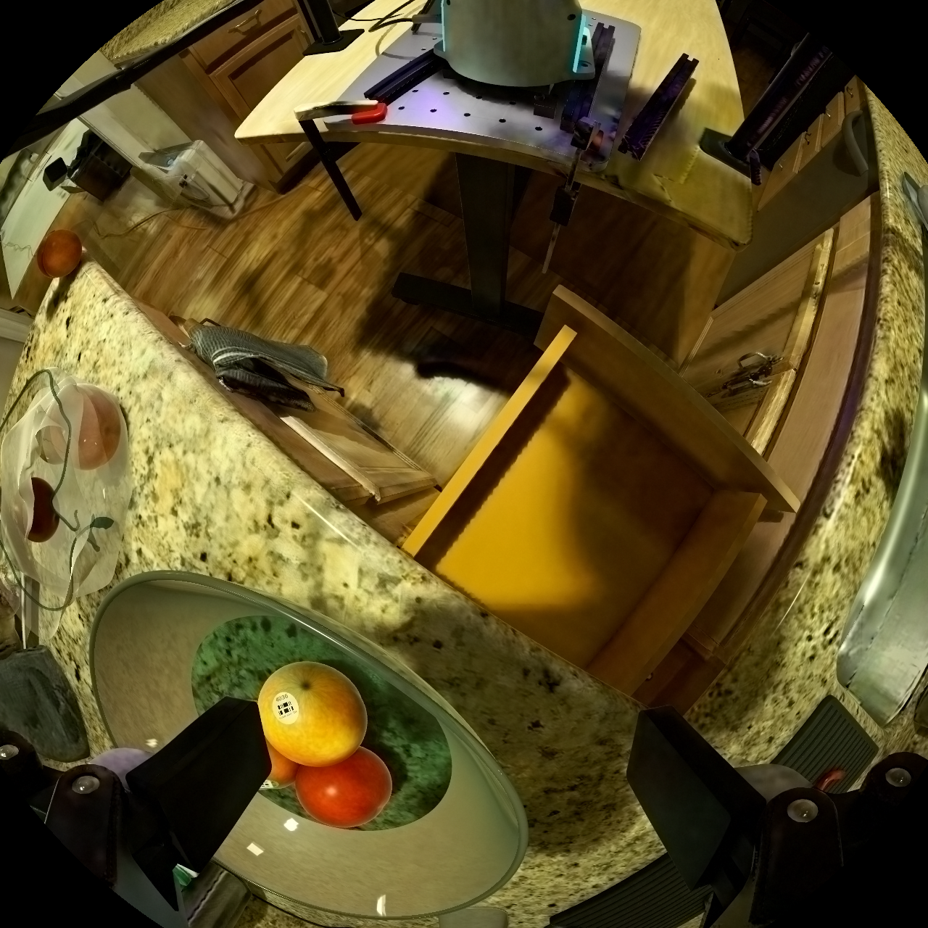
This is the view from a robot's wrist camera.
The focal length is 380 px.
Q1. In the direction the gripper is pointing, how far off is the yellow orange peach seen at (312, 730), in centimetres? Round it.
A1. Approx. 9 centimetres.

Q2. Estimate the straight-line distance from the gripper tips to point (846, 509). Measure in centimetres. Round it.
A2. roughly 36 centimetres

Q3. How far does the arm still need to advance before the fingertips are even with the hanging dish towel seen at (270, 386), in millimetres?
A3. 327 millimetres.

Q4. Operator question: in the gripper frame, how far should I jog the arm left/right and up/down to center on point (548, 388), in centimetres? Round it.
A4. In the gripper's frame, pointing the fingers straight at point (548, 388) calls for a shift of 9 centimetres right and 17 centimetres up.

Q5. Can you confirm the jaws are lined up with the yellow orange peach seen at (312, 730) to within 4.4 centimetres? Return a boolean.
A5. false

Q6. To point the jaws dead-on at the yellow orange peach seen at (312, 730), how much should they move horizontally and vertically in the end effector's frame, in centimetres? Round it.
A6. It's 7 centimetres left and 7 centimetres down in the gripper's frame.

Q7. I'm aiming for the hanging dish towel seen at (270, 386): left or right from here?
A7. Left for the hanging dish towel seen at (270, 386).

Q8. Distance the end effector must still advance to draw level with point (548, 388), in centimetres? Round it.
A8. About 30 centimetres along the axis.

